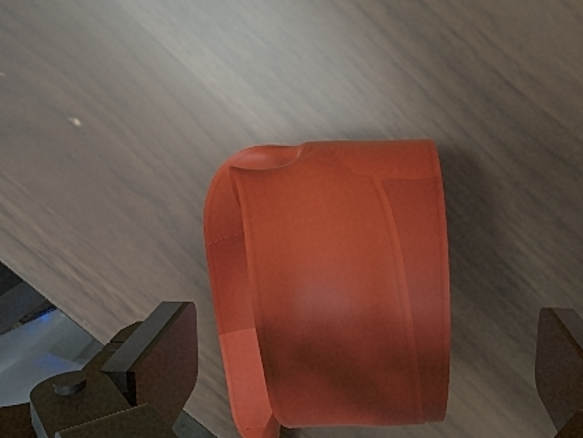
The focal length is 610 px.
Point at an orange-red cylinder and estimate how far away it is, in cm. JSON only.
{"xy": [312, 281], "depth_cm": 15.1}
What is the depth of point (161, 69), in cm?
22.5
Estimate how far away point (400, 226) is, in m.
0.156
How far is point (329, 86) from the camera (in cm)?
22.6
